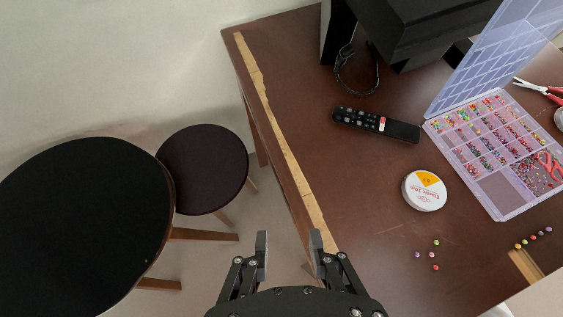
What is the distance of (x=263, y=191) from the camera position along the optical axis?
3.772ft

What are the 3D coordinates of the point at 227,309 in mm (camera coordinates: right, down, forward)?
(-27, 76, 111)

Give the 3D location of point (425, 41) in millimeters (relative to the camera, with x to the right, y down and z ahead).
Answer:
(199, -161, 304)

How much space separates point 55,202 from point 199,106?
461 millimetres

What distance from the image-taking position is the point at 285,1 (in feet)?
1.755

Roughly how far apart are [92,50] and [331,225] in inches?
23.93

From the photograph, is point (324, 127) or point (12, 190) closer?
point (324, 127)

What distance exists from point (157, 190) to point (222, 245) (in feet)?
1.877

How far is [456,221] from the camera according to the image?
0.353 m

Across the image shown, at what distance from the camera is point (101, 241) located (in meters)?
0.537

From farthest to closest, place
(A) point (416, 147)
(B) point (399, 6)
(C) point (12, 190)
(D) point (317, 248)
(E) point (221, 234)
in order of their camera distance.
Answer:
(E) point (221, 234) > (C) point (12, 190) > (A) point (416, 147) > (B) point (399, 6) > (D) point (317, 248)

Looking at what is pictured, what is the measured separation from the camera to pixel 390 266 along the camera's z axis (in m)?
0.328

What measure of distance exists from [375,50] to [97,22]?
1.885 feet

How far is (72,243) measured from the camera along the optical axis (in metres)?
0.536

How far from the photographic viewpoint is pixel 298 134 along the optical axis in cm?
40.9

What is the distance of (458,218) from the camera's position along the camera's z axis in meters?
0.355

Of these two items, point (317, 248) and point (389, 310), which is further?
point (389, 310)
